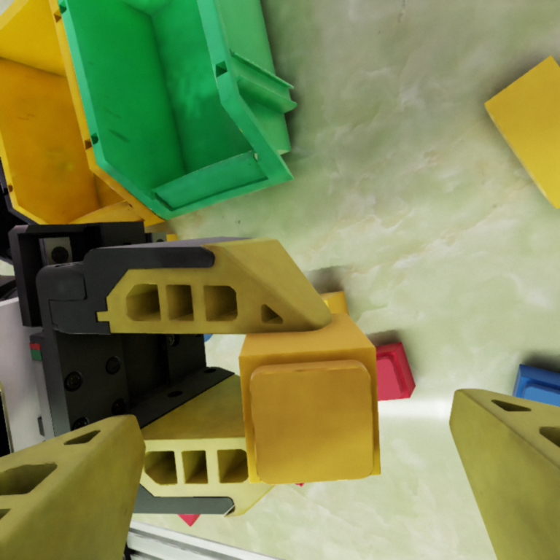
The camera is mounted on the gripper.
The point at 80,12 has a depth from the camera of 26.0cm.
The range from the camera to the yellow-orange toy brick seen at 292,384 is 8.3cm.
The range from the camera to the green container seen at 157,105 is 30.7cm.
Out of the point at 112,196 and the point at 92,343, closest to the camera is the point at 92,343.
